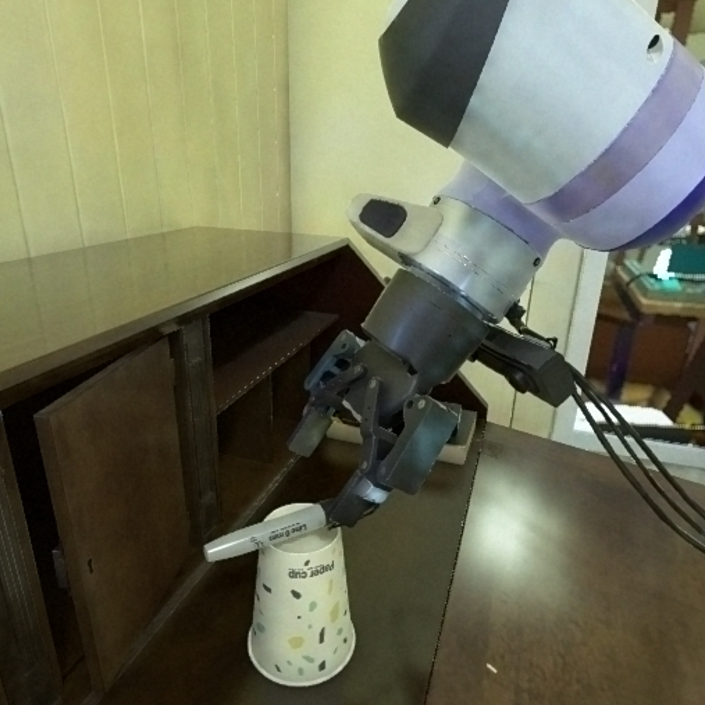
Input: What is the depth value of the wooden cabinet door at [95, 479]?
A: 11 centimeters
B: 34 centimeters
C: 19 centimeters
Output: B
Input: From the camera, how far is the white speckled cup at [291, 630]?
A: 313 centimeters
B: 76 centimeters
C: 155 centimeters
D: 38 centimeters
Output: D
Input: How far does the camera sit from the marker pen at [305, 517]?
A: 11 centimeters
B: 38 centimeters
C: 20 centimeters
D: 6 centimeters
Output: B
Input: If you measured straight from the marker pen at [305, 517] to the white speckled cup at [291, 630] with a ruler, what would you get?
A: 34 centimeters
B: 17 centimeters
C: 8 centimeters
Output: C
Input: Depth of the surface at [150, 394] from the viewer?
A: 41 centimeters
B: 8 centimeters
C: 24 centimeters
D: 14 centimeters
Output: A
